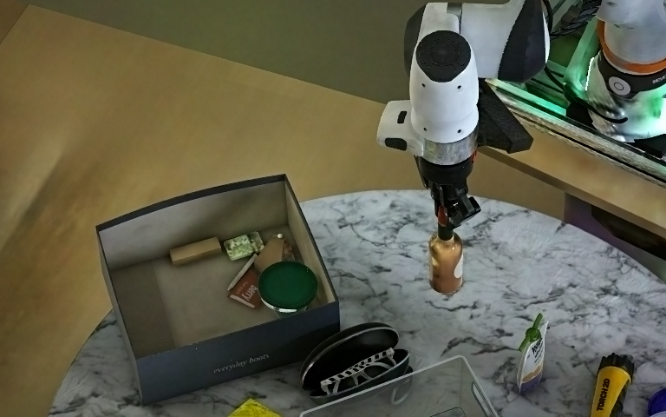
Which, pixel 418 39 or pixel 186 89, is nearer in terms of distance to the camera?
pixel 418 39

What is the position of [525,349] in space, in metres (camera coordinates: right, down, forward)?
(0.288, 0.211, 2.981)

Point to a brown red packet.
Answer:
(241, 293)

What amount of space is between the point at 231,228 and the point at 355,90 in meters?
1.25

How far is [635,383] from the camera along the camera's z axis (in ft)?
9.63

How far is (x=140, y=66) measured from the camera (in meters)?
4.39

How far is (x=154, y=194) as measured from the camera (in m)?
4.16

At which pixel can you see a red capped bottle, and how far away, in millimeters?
(440,281), 2854 millimeters

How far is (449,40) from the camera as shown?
98.05 inches

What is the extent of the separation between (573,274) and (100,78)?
5.317 ft

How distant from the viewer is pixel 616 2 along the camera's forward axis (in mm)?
2811

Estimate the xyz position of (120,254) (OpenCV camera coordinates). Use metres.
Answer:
(-0.329, 0.072, 3.088)

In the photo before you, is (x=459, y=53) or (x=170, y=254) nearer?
(x=459, y=53)

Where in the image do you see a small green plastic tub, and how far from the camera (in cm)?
(284, 294), 298.0 cm

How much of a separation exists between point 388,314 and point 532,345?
27.0cm

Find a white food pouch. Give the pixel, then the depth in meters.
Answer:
(536, 348), 2.872 meters

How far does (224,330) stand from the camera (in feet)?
9.91

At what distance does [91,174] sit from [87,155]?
0.183 feet

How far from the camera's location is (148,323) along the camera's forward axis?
303.4cm

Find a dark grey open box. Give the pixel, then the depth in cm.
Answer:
(220, 332), 301.9 cm

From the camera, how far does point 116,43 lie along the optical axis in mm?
4443

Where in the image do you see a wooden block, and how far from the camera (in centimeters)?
(189,250), 310.6 centimeters

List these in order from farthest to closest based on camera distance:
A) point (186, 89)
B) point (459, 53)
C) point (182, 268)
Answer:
1. point (186, 89)
2. point (182, 268)
3. point (459, 53)
